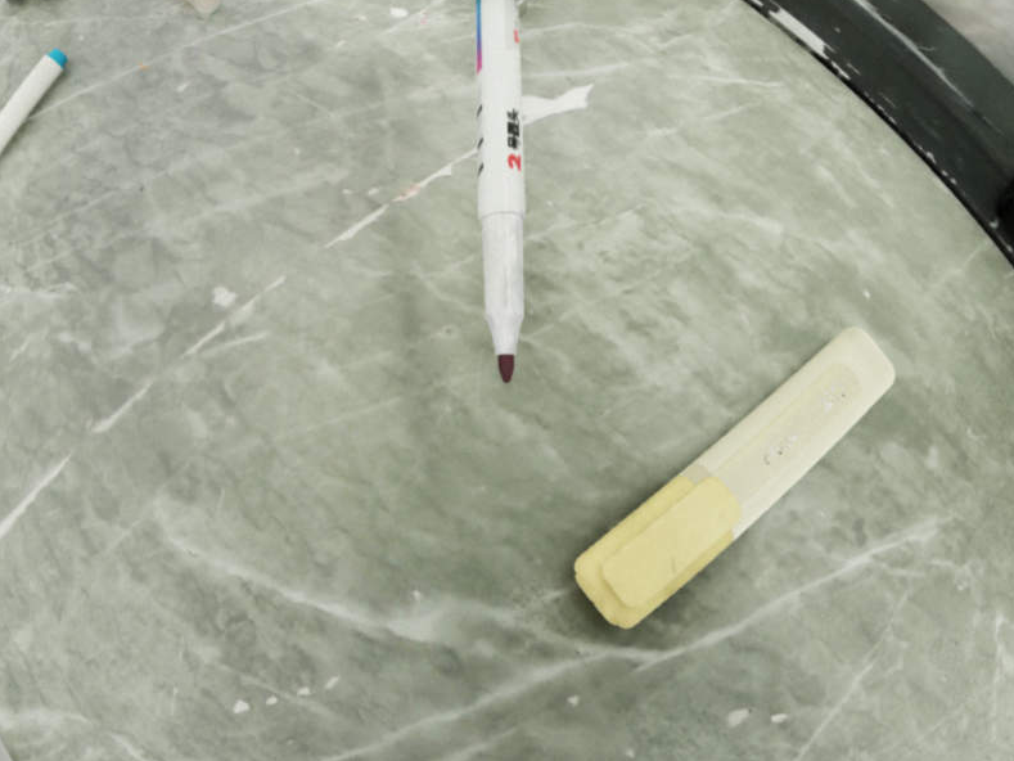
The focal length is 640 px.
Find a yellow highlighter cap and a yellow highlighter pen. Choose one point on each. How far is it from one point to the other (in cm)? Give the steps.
Yellow highlighter cap: pixel (632, 558), depth: about 15.6 cm
Yellow highlighter pen: pixel (838, 368), depth: about 17.3 cm
Offset in the image plane: about 8.5 cm
Depth offset = 17.3 - 15.6 = 1.7 cm
Distance = sqrt(offset in the image plane^2 + depth offset^2) = sqrt(8.5^2 + 1.7^2) = 8.7 cm
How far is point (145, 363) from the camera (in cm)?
18.5
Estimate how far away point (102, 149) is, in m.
0.205
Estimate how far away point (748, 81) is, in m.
0.215
